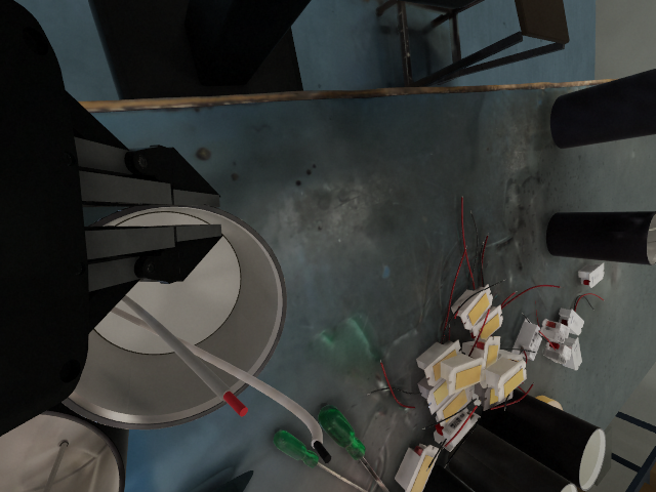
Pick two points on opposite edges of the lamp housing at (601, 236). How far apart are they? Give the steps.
Actual size: about 10.0 cm
Edges: (601, 212), (601, 260)
Apparent size = 260 - 212 = 48 px
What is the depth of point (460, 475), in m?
0.568
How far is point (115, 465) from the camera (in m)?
0.201
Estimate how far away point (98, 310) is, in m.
0.095
